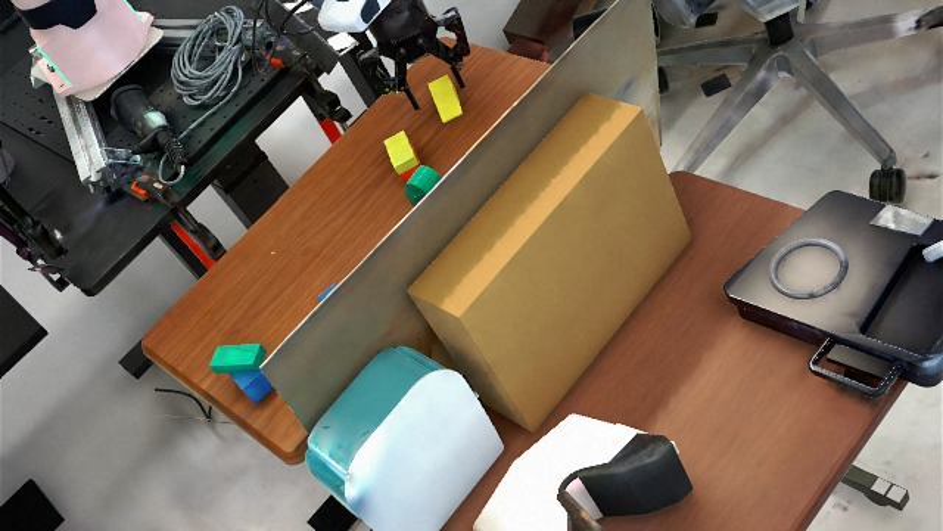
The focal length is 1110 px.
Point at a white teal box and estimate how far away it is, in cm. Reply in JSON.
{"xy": [411, 422], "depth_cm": 111.5}
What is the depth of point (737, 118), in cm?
215.7
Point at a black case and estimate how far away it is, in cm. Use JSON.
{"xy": [849, 270], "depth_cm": 115.6}
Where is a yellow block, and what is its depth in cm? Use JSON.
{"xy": [445, 93], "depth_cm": 144.5}
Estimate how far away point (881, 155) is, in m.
1.969
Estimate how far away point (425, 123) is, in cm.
145.1
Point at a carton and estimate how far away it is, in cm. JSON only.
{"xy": [570, 229], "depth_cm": 116.6}
